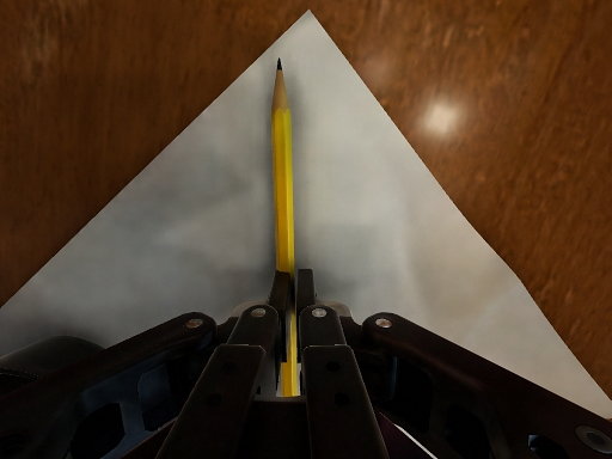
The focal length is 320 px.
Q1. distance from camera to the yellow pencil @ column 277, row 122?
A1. 12.1cm

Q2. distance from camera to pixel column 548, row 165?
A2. 13.8cm

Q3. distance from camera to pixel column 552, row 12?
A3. 12.3cm

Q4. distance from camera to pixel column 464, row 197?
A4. 14.2cm

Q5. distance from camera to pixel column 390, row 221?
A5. 14.3cm

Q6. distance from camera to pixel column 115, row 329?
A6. 16.0cm

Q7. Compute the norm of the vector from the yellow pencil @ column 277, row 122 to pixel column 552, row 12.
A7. 11.4cm

